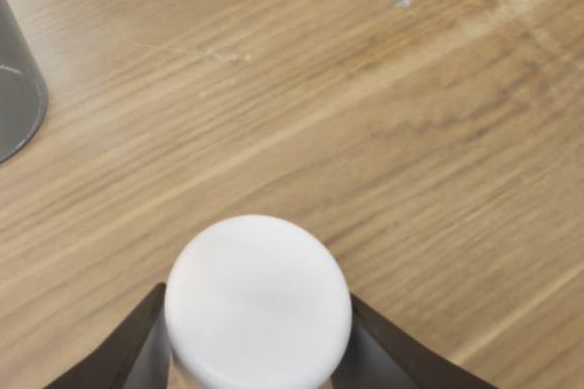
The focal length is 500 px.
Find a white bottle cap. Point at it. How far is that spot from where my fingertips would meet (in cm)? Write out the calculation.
Where the fingertips would meet: at (242, 295), depth ≈ 11.0 cm
White bottle cap: at (238, 282), depth ≈ 8.7 cm
Forward = object depth - fingertip depth = 8.7 - 11.0 = -2.3 cm
Right of the fingertips ≈ -0.2 cm
Down from the fingertips ≈ -1.0 cm
Distance = sqrt(forward^2 + right^2 + down^2) = sqrt((-2.3)^2 + (-0.2)^2 + (-1.0)^2) = 2.5 cm
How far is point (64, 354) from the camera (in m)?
0.174
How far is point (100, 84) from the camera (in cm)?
23.8
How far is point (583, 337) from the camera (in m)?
0.176
